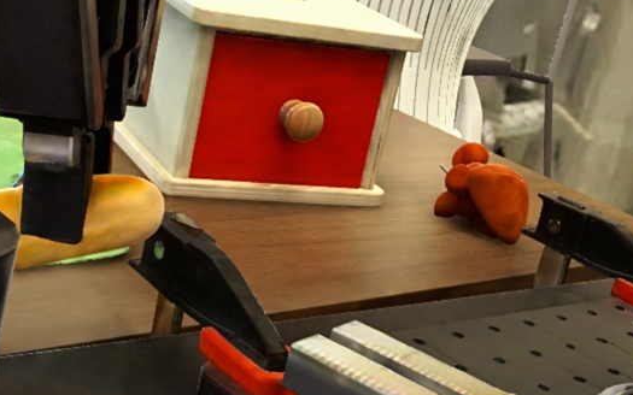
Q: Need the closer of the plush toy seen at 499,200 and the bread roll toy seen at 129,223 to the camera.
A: The bread roll toy
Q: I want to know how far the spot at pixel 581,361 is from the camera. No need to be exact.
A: Roughly 54 cm
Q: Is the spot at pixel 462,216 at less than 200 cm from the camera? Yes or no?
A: Yes
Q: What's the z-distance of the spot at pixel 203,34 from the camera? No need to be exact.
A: Roughly 67 cm
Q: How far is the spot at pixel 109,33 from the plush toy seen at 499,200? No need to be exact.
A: Roughly 40 cm
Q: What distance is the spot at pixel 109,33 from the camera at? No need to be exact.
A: Roughly 39 cm
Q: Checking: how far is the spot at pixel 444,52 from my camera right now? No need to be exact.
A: Roughly 172 cm
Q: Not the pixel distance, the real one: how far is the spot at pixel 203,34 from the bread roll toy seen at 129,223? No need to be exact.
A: Roughly 29 cm
